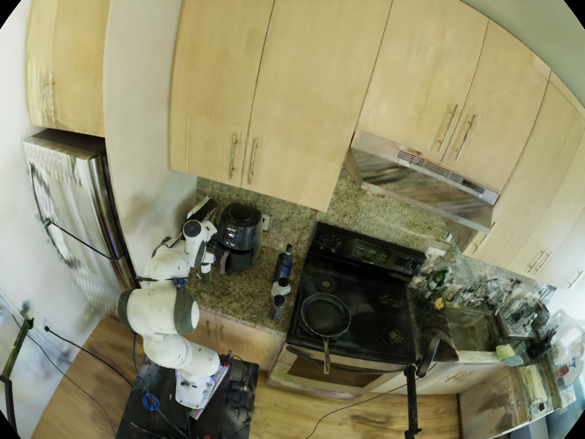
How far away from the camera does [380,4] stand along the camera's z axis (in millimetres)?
563

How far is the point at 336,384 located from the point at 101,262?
1.61 metres

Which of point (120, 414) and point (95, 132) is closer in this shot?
point (95, 132)

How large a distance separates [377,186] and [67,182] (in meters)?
1.24

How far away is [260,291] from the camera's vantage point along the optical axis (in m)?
1.35

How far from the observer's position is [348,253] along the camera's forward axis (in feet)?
4.70

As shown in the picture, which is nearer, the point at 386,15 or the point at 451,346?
the point at 386,15

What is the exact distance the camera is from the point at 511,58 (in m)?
0.51

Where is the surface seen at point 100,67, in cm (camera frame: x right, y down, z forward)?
(-62.0, -49.2, 48.8)

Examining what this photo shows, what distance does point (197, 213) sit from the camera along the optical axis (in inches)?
53.32

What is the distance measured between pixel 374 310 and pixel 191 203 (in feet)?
4.42

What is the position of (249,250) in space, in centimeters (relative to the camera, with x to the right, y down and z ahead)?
(-25.1, 18.1, 137.8)

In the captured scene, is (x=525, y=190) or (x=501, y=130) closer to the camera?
(x=501, y=130)

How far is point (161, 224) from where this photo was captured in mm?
1184

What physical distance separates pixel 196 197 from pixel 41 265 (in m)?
1.25

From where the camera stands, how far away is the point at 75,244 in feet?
3.03

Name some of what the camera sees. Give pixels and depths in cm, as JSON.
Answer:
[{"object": "air fryer", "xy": [240, 254], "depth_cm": 133.0}, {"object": "fridge door", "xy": [65, 188], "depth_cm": 70.0}, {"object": "cabinet door", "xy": [203, 76], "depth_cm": 82.4}, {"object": "frying pan", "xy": [317, 308], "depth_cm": 125.5}]

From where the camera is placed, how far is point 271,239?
1.61 metres
